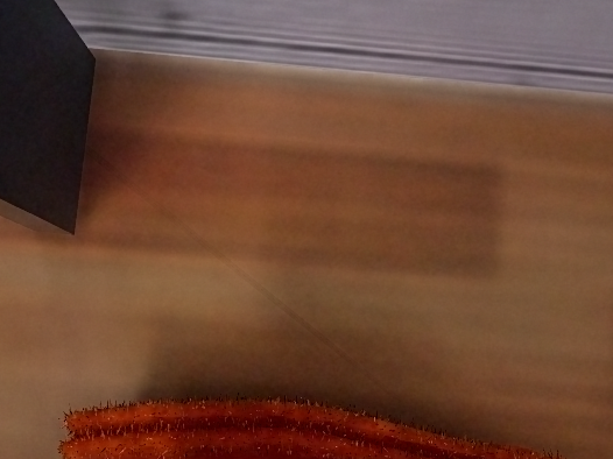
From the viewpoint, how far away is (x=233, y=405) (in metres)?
0.131

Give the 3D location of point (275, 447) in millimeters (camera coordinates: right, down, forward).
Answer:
(-6, 42, 130)

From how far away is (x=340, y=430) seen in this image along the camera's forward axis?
133 millimetres

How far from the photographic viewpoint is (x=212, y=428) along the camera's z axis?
13.3 cm

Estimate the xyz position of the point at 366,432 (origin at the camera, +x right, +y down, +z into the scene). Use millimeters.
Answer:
(12, 39, 132)

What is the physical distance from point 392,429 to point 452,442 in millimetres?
12

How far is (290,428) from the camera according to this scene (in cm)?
13.5

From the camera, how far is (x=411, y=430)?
0.434 ft

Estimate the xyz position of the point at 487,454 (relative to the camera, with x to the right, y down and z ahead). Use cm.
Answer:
(3.4, 4.3, 12.8)

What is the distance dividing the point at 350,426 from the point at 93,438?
48 mm

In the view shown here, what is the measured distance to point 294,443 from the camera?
0.129m

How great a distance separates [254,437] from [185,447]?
0.042ft

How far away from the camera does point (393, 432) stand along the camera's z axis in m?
0.132

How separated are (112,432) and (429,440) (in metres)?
0.061

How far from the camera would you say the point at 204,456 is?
0.429 ft

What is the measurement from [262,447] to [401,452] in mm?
26

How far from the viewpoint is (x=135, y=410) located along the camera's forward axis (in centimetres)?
13.0
